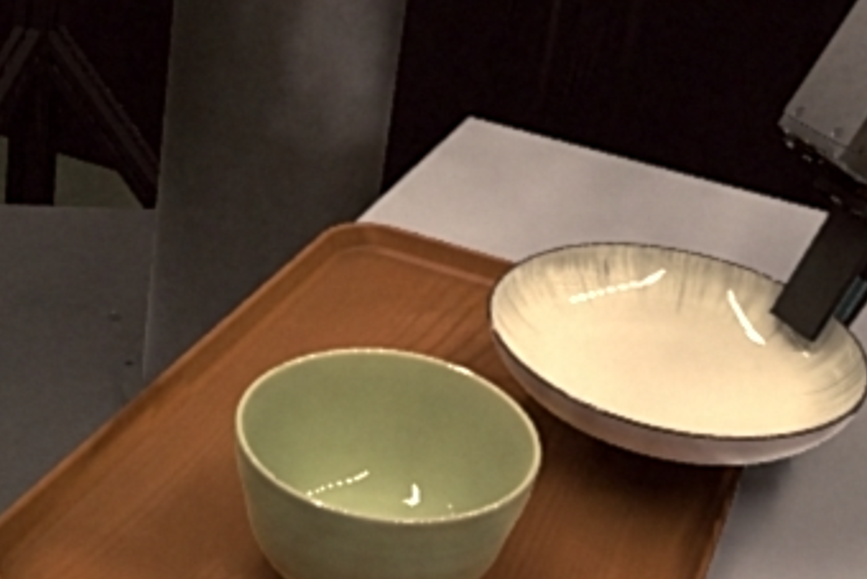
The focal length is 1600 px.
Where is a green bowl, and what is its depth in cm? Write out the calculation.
Position in the image: (345, 473)
Edge pixels: (239, 476), (534, 476)
Size in the image = 534 - 239 = 295 px
Real size ≈ 11.6 cm
Distance from the camera = focal length · real size / size in the image = 1600 · 11.6 / 295 = 62.9 cm
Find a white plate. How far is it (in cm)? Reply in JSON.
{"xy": [608, 363], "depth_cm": 76.5}
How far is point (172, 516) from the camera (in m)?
0.67
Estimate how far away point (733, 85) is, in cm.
210.9
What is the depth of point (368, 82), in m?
1.06
